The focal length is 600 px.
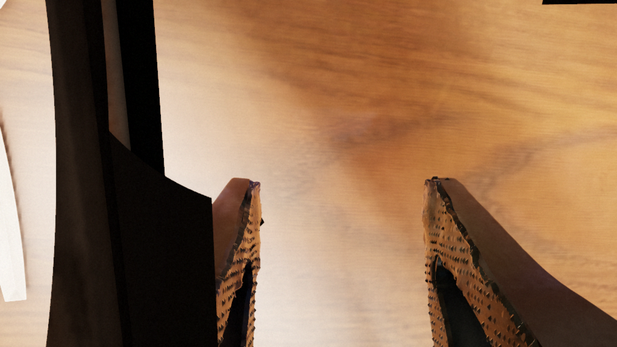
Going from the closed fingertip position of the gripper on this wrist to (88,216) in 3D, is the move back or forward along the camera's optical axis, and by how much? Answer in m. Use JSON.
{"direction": "back", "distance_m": 0.098}

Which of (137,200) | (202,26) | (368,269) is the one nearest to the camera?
(137,200)

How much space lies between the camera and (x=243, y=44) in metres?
0.232

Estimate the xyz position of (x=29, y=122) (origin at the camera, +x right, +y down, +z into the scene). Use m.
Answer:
(-0.103, -0.019, 0.223)

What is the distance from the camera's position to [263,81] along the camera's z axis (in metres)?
0.238

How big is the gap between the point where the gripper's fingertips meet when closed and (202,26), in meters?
0.134

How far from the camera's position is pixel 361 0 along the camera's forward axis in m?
0.237

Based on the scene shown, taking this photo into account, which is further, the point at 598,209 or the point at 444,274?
the point at 598,209

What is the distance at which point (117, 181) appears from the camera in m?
0.018

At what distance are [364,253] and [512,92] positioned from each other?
97 mm

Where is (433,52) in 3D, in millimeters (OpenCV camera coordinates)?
(52, -50, 251)

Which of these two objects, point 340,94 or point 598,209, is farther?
point 598,209

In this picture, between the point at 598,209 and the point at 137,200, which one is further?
the point at 598,209

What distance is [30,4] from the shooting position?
0.690ft

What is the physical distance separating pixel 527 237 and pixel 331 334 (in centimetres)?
10.6

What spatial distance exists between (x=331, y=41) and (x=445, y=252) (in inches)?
6.12

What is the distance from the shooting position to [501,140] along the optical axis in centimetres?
27.2

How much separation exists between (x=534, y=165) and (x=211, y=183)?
14.9cm

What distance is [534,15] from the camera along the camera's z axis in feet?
0.841

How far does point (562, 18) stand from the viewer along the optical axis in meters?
0.260

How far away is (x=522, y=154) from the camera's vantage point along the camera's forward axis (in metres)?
0.277

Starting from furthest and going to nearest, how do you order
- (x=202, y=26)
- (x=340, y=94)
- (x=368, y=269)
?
(x=368, y=269)
(x=340, y=94)
(x=202, y=26)

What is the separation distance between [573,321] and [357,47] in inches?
7.35

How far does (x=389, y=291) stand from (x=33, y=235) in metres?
0.157

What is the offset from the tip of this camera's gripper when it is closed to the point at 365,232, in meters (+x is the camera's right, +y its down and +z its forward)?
(0.020, 0.021, 0.154)

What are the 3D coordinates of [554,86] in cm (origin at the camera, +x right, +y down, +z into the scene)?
(11.0, -3.9, 26.9)

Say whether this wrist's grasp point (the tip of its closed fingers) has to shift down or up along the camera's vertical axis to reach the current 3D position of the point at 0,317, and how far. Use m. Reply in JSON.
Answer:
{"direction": "down", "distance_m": 0.053}
